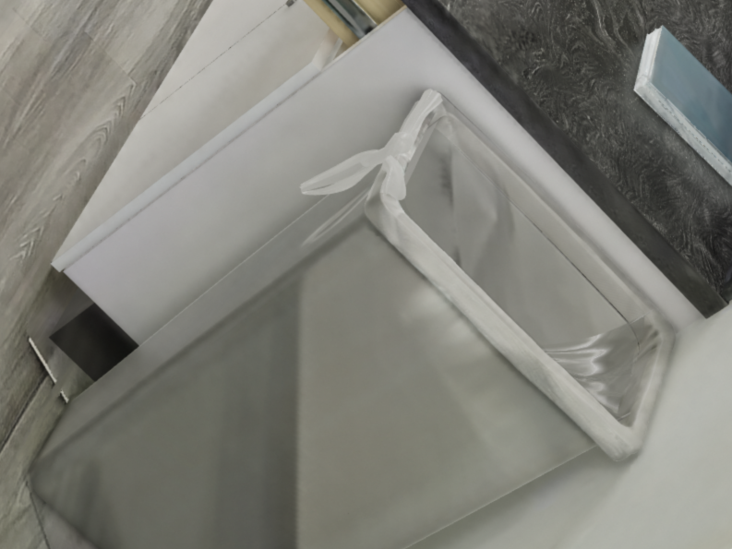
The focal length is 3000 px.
How far is the white cabinet panel located at (244, 69) from me, looking through this camera, in feet? Answer in JSON. -> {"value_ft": 14.1}
How far is the trash bin located at (316, 407) from me, looking through this camera, in feet? Answer in JSON. -> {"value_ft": 13.0}
How far is the clear bin liner located at (506, 233) from me, looking through this camera, in feet? Answer in JSON. -> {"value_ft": 13.2}
How far is the spot at pixel (28, 369) from me, looking through this camera, in feet? Answer in JSON. -> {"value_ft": 14.1}
How far is the spot at pixel (215, 16) from me, looking through this camera, in feet? Answer in JSON. -> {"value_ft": 15.8}
How far is the spot at pixel (143, 365) from me, looking through this camera, in feet? Answer in JSON. -> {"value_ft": 13.5}
Find the distance between the spot at pixel (229, 346) and the camera. (in feet) Answer in JSON. -> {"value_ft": 12.9}
